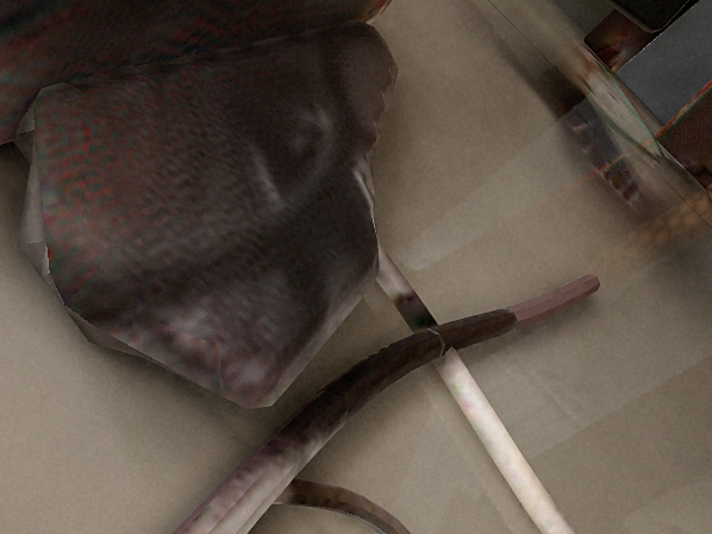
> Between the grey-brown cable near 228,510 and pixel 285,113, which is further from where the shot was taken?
pixel 285,113
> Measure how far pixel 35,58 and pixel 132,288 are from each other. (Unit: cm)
3.2
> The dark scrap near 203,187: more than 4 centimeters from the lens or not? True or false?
True.
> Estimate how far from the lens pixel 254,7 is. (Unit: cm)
11.1
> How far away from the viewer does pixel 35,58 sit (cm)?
7.2
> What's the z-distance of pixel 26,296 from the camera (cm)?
7.4
